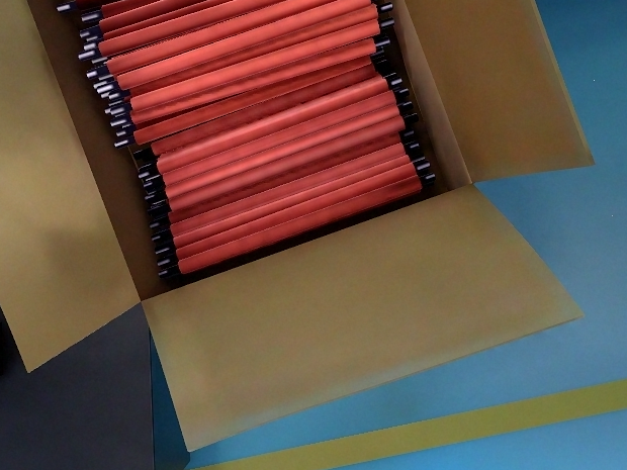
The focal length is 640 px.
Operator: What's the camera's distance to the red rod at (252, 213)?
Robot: 60.1 cm.
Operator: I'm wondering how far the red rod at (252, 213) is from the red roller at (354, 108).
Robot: 13.7 cm.
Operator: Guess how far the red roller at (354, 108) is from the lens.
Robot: 60.5 cm.
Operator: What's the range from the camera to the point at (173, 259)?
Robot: 60.0 cm.
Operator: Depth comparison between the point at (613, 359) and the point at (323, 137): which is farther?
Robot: The point at (613, 359).
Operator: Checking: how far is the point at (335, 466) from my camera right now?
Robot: 119.0 cm.
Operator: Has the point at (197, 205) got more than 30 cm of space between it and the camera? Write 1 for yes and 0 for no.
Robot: 1
